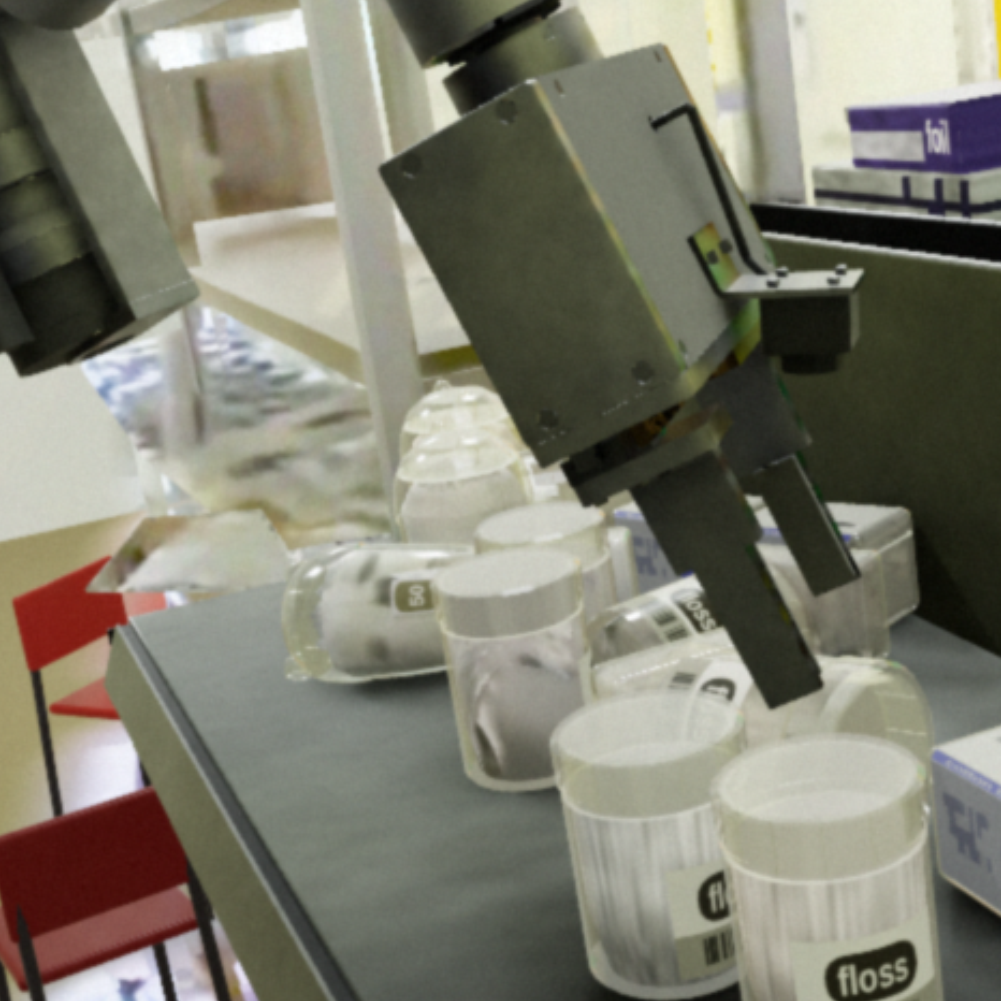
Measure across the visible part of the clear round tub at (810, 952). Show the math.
Real size ≈ 5.8 cm
Edge pixels: (739, 971), (938, 953)
Apparent size = √((938 − 739)² + (971 − 953)²) = 200 px
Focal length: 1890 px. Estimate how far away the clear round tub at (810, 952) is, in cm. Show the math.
Distance = focal length × real size ÷ apparent size = 1890 × 5.8 ÷ 200 = 54.8 cm
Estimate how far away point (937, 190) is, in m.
1.02
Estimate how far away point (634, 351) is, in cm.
44.4
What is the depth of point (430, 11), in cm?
48.7
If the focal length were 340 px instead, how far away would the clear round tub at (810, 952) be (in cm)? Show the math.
Distance = focal length × real size ÷ apparent size = 340 × 5.8 ÷ 200 = 9.9 cm
